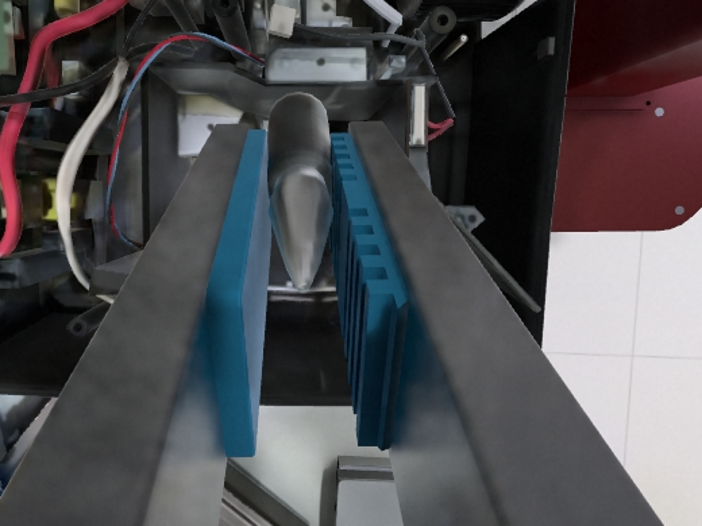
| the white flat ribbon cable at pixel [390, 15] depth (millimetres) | 169 |
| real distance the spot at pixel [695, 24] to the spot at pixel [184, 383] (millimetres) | 534 |
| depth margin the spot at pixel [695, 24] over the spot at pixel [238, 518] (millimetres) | 183 |
